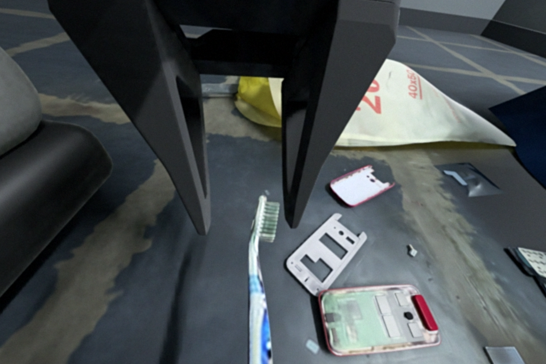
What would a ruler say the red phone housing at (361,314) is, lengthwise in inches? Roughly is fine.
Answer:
Around 4in
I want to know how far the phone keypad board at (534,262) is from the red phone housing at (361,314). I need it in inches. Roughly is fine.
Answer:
Around 10in
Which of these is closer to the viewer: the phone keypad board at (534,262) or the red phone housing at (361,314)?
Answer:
The red phone housing
